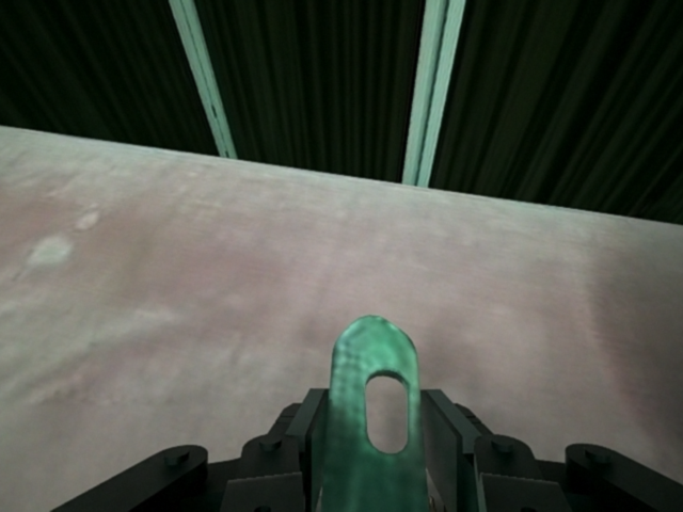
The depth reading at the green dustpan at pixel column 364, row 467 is 10.2 centimeters.
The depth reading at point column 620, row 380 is 18.2 centimeters.
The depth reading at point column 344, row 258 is 24.0 centimeters.
